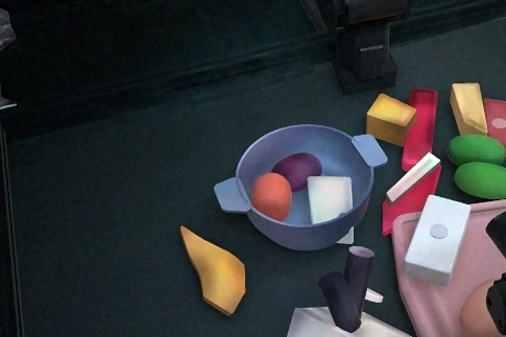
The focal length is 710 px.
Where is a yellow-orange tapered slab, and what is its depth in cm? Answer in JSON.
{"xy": [221, 285], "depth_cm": 59.8}
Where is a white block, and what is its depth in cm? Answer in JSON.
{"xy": [440, 254], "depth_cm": 59.4}
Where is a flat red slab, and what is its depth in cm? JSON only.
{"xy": [409, 188], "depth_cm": 66.9}
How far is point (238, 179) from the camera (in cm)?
62.5
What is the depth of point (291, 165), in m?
0.662
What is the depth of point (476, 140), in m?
0.683
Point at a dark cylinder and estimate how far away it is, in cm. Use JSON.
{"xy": [357, 281], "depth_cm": 44.3}
